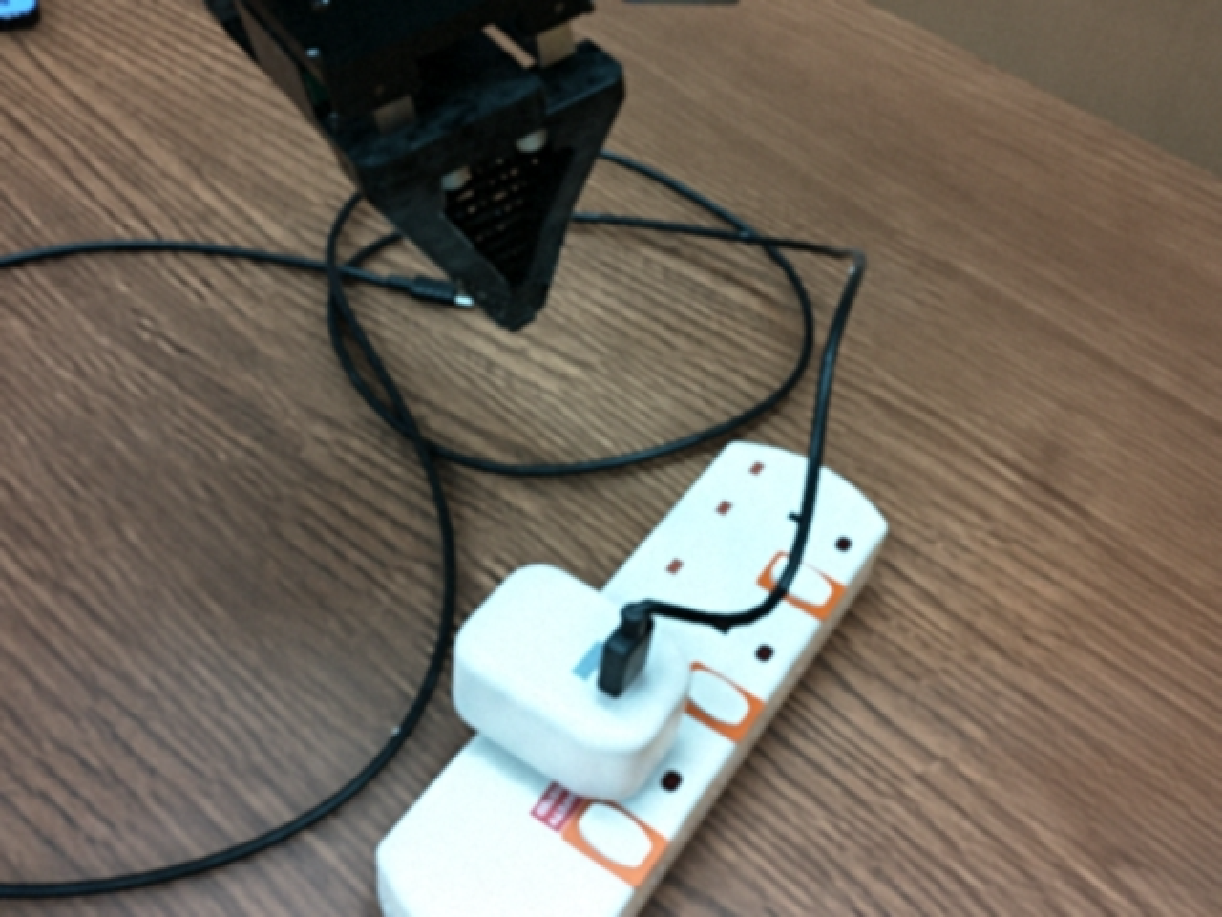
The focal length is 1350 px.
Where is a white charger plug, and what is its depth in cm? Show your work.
Position in the image: (537, 679)
Edge pixels: (473, 617), (669, 746)
Size in pixels = √((669 - 473)² + (746 - 617)²) = 235 px
Actual size ≈ 6.2 cm
Distance from the camera = focal length × actual size / size in pixels = 1350 × 6.2 / 235 = 35.6 cm
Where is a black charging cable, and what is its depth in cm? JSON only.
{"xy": [109, 887], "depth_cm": 35.6}
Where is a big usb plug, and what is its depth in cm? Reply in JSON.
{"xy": [634, 650], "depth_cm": 33.3}
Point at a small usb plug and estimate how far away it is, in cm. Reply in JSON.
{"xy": [442, 297], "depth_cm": 53.0}
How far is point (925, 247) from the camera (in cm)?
59.6
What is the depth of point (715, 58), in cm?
68.7
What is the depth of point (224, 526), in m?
0.45
